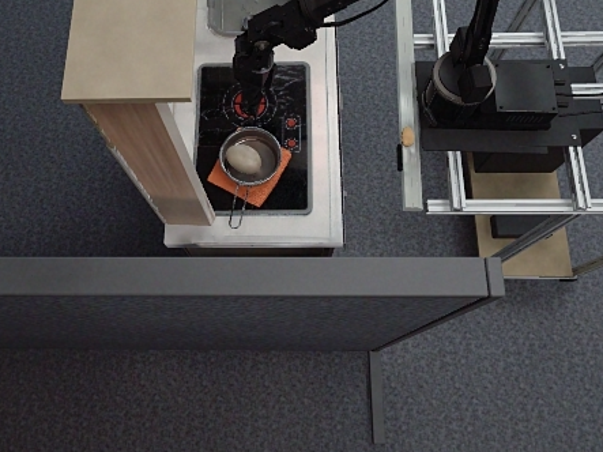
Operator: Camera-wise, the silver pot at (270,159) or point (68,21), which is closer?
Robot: The silver pot at (270,159).
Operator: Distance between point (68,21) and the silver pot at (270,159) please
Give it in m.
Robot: 1.21m.
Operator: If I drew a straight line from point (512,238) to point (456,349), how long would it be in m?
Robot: 0.32m.
